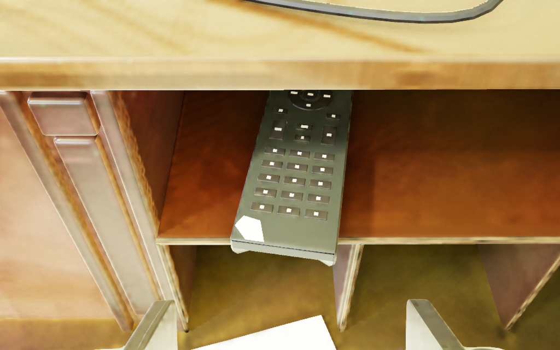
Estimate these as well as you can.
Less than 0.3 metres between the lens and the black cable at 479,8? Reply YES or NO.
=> YES.
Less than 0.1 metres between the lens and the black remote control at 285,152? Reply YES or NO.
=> NO.
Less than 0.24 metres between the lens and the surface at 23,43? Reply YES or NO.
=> YES.
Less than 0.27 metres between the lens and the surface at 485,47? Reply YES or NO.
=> YES.
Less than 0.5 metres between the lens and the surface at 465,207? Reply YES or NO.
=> YES.
